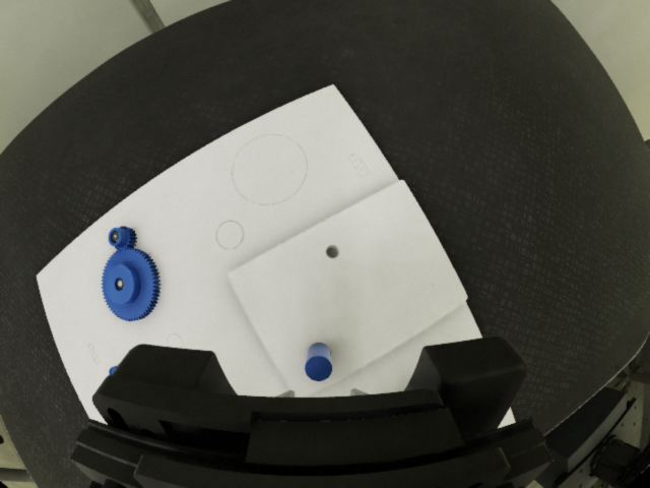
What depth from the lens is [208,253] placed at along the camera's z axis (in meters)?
0.213

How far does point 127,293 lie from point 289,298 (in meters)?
0.133

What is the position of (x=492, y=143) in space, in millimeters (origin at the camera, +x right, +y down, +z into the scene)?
(165, -99, 238)

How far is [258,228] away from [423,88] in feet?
0.678

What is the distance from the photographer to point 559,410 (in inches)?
7.83

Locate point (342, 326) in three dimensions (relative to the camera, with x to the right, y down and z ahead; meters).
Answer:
(0.012, 0.058, 0.195)

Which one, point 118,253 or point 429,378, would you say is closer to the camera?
point 429,378

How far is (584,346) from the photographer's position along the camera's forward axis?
21.2 centimetres

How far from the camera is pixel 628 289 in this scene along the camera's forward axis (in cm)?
22.2

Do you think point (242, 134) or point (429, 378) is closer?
point (429, 378)

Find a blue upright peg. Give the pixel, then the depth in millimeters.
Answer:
(319,369), 156 millimeters

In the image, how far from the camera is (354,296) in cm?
19.8

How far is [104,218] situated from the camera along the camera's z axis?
0.215 meters

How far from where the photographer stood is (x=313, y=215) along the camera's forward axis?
218 millimetres

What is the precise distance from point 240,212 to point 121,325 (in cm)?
15.1

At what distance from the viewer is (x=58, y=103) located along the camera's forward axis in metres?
0.239

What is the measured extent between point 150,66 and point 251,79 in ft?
0.456
